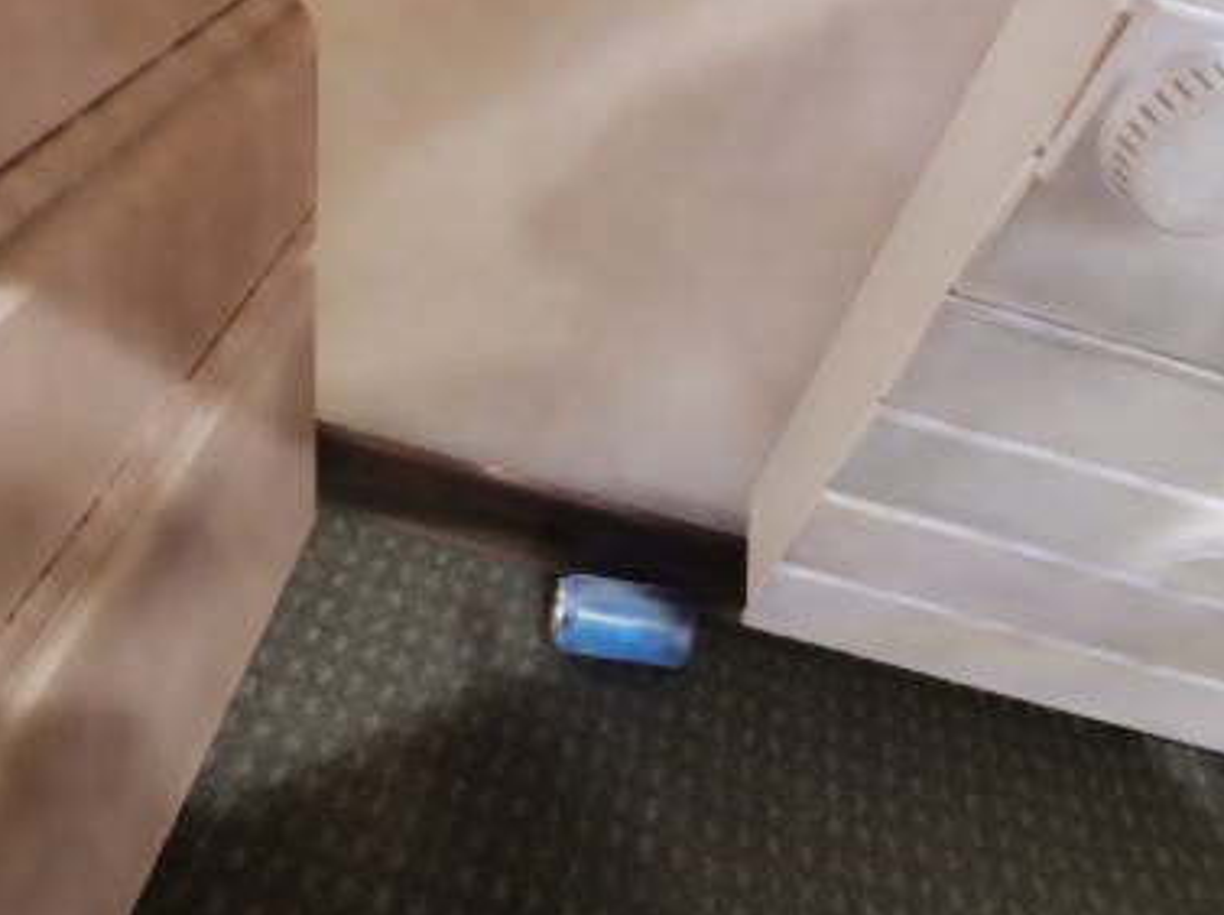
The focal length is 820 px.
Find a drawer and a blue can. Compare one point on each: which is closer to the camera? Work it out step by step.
Drawer: pixel (73, 799), depth ≈ 33.8 cm
Blue can: pixel (576, 618), depth ≈ 68.1 cm
Depths: 33.8 < 68.1
Answer: drawer
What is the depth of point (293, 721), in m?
0.625
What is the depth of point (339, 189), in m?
0.551
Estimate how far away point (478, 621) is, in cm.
72.3
